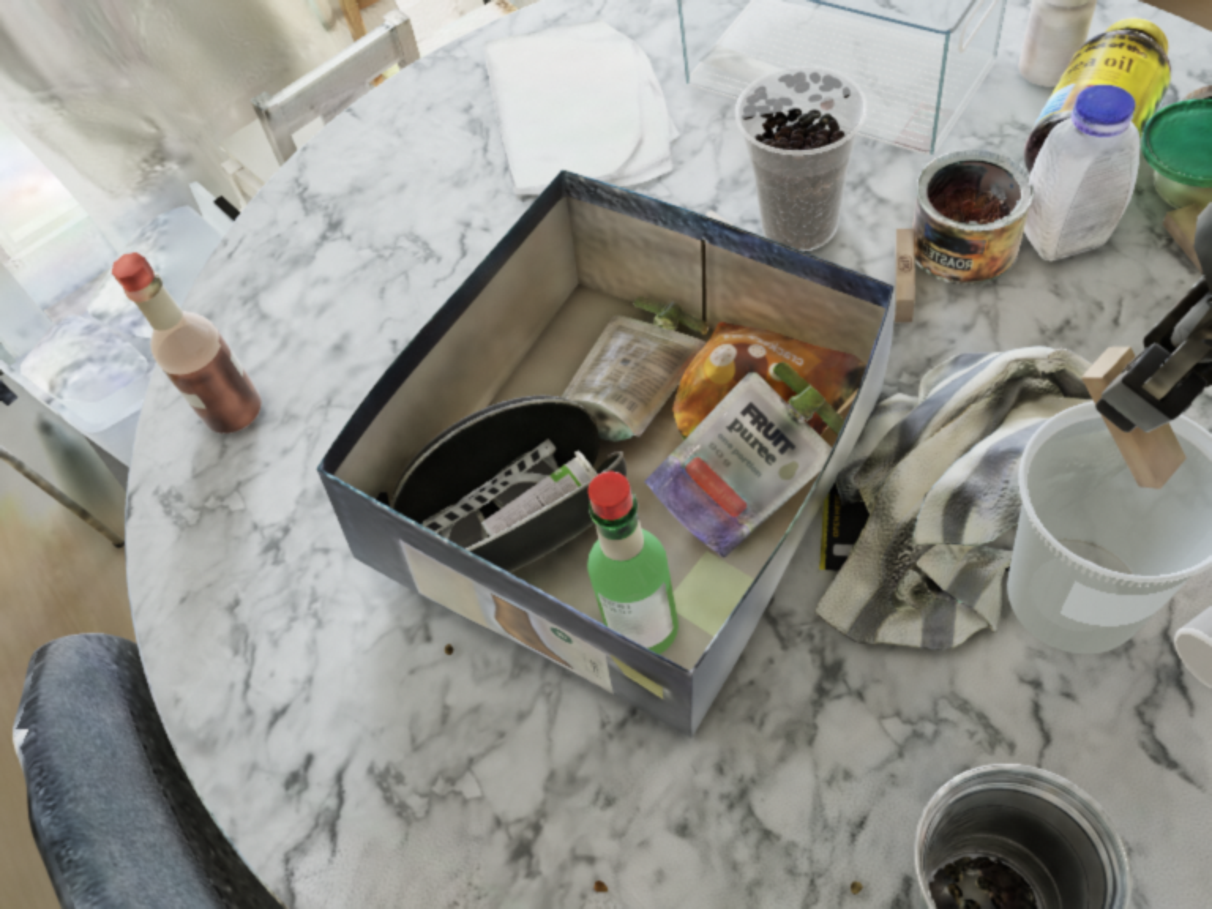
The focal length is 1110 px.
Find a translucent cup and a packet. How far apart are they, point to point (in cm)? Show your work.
Translucent cup: at (813, 193), depth ≈ 85.4 cm
Packet: at (720, 477), depth ≈ 74.7 cm
Offset across the image ≈ 23.1 cm
Depth offset = 85.4 - 74.7 = 10.7 cm
Total distance = √(offset across the image² + depth offset²) = √(23.1² + 10.7²) = 25.5 cm
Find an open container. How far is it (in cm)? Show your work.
Location: (980, 261)
Edge pixels: (964, 283), (979, 149)
Size in the image = √((979 - 964)² + (283 - 149)²) = 135 px
Physical size ≈ 10.5 cm
Distance from the camera = focal length × physical size / size in the image = 1110 × 10.5 / 135 = 86.3 cm
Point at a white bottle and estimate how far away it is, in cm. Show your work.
Location: (1092, 190)
Edge pixels: (1033, 185), (1131, 195)
Size in the image = √((1131 - 1033)² + (195 - 185)²) = 99 px
Physical size ≈ 7.2 cm
Distance from the camera = focal length × physical size / size in the image = 1110 × 7.2 / 99 = 80.7 cm
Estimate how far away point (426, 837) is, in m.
0.693
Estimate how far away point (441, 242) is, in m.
0.979
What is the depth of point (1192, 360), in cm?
46.2
